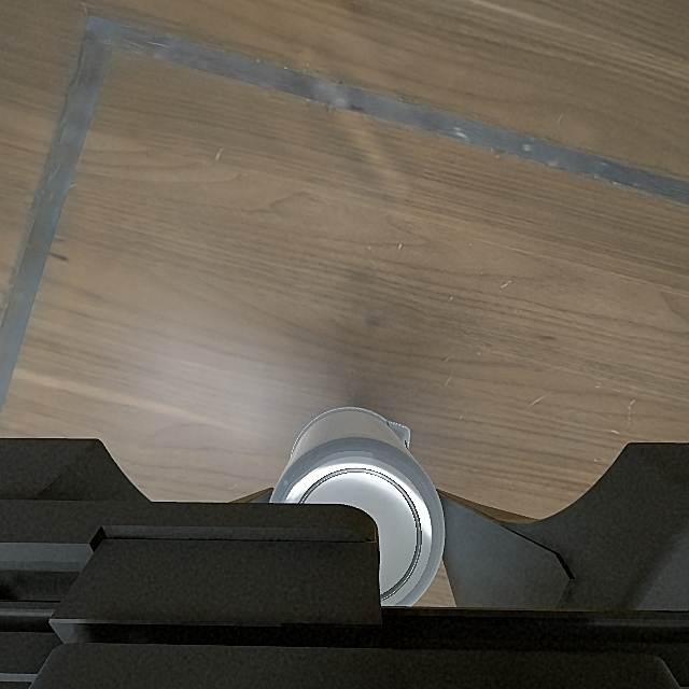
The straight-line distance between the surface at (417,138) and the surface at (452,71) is 0.058 m.
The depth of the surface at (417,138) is 0.254 m.
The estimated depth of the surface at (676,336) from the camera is 0.264 m.
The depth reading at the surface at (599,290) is 0.261 m.
